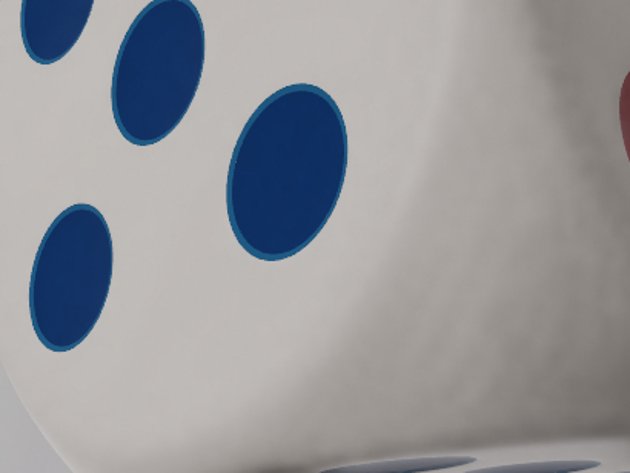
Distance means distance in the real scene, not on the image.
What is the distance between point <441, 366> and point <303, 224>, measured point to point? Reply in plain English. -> They're about 0.7 inches apart.
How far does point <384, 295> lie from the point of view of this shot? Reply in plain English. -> The depth is 3.7 inches.
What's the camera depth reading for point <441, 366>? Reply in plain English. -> It's roughly 3.8 inches from the lens.
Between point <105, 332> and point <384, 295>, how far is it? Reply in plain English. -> About 1.4 inches, straight-line.
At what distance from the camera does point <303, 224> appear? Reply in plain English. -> Approximately 4.0 inches.
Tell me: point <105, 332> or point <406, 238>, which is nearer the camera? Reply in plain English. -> It looks like point <406, 238> is nearer.
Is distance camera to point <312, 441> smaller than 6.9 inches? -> Yes.
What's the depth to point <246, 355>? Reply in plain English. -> Point <246, 355> sits about 4.0 inches away.
